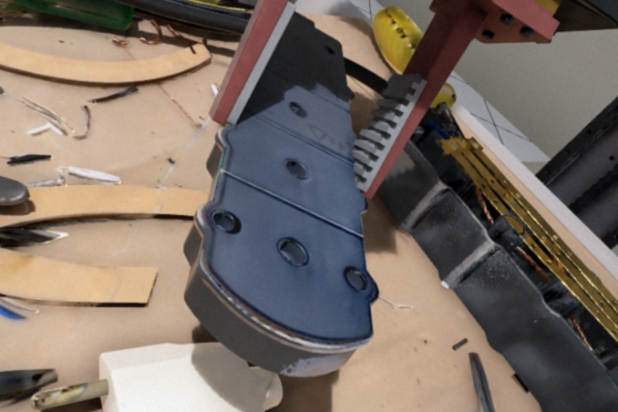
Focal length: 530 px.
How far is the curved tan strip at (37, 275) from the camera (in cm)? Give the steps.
Physical size ≈ 1.6 cm
Opposite edges: (34, 304), (40, 256)
Size in pixels = √((40 − 34)² + (304 − 256)²) = 48 px
Depth = focal length × physical size ÷ size in pixels = 530 × 1.6 ÷ 48 = 17.7 cm
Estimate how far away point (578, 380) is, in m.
0.206
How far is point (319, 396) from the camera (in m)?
0.180
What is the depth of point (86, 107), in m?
0.232
